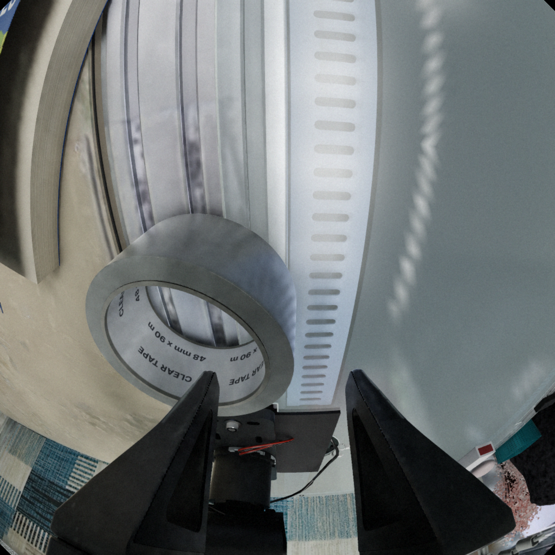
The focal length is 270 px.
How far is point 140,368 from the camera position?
124mm

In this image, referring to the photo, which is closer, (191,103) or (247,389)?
(191,103)

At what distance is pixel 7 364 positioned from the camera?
218 mm

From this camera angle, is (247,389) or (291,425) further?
(291,425)

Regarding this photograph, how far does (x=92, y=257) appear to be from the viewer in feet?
0.432

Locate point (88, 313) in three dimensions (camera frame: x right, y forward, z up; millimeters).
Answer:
(-86, 98, -16)

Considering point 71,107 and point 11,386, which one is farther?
point 11,386

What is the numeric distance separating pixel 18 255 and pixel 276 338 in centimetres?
15.6

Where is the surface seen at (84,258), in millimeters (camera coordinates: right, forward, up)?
(-118, 132, 11)

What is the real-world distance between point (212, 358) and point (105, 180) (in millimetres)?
121

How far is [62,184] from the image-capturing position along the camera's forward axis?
0.352 ft

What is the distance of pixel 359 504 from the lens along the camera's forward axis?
6.6cm

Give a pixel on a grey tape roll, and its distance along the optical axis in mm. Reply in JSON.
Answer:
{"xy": [130, 319], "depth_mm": 127}

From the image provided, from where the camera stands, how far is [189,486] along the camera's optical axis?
0.069 m

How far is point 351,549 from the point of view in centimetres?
30.6

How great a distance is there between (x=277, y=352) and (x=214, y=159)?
0.086 metres

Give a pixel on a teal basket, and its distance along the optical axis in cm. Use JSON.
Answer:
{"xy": [528, 439], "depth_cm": 32.3}

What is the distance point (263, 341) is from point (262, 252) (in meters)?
0.038

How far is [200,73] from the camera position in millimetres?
87
